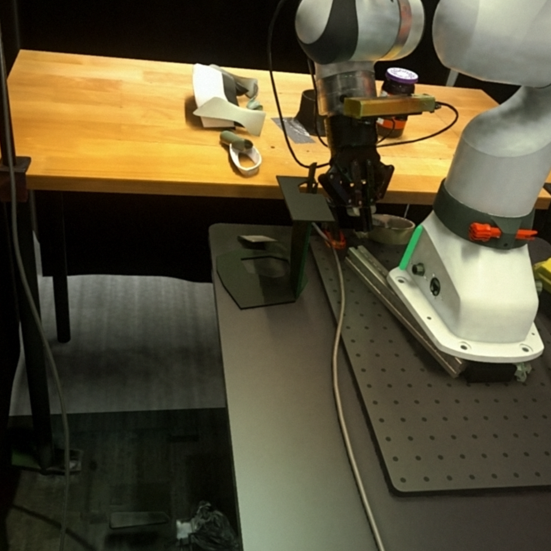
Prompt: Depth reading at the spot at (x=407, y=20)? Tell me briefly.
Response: Looks like 0.79 m.

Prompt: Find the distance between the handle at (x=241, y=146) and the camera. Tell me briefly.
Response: 1.11 m.

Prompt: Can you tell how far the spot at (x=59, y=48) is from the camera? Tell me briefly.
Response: Roughly 1.66 m from the viewpoint.

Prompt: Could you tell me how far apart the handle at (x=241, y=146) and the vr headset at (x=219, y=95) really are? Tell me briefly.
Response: Close to 0.15 m.

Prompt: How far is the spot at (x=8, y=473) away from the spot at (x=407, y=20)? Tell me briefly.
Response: About 1.36 m apart.

